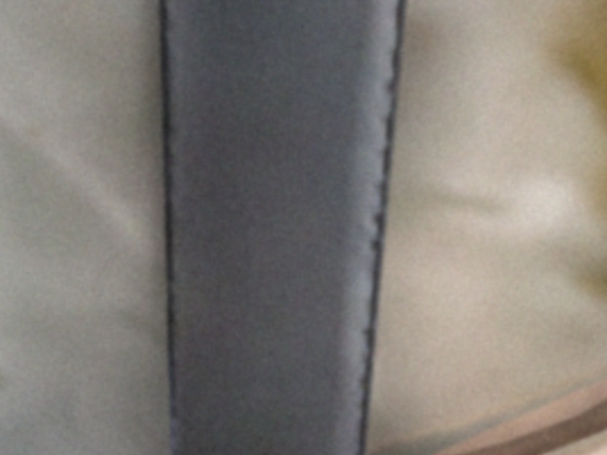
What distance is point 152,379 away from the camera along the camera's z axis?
0.162 metres

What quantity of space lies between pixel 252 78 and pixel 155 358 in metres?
0.059

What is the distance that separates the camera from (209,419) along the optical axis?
0.452 feet

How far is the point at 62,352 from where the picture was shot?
15.9 centimetres

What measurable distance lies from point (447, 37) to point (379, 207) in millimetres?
28

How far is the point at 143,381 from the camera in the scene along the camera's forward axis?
162mm

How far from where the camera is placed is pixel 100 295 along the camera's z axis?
0.507ft

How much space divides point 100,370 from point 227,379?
0.034m

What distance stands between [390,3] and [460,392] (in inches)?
2.85

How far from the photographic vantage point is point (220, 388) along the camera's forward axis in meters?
0.136

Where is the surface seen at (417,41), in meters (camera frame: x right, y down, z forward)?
(0.015, -0.024, 0.139)

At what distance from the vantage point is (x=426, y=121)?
14.4 cm

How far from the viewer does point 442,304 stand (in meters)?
0.157

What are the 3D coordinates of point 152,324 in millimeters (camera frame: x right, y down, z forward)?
(-23, 15, 157)

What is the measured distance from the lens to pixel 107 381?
0.530 feet

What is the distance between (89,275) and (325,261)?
4.3 cm

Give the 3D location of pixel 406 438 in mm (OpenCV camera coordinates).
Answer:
(17, 35, 168)

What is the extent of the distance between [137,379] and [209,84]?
0.200ft
